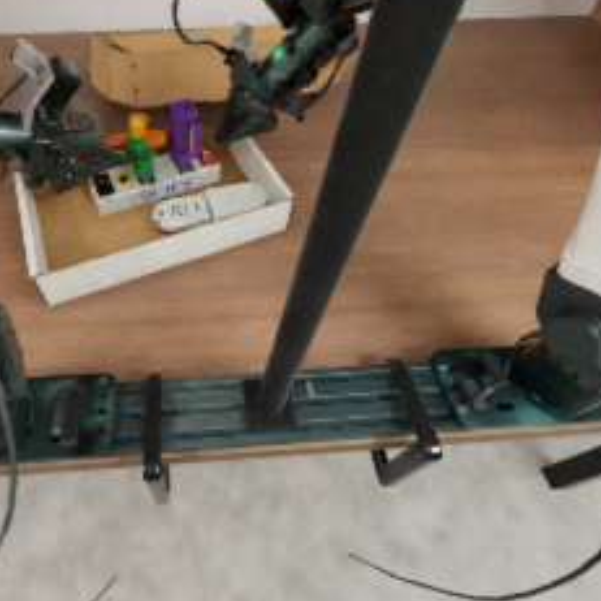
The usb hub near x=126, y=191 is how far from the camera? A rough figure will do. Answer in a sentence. Its depth is about 0.50 m.
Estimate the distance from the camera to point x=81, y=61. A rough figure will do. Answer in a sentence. Point x=81, y=61 sits about 0.67 m away.
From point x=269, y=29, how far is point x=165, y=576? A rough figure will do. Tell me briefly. 1.15 m or so.
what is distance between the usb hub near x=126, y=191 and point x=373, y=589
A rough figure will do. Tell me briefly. Roughly 0.97 m in a straight line.
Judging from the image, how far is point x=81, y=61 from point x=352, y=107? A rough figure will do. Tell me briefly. About 0.79 m, straight-line.
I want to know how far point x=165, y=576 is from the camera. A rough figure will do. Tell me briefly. 1.00 m.
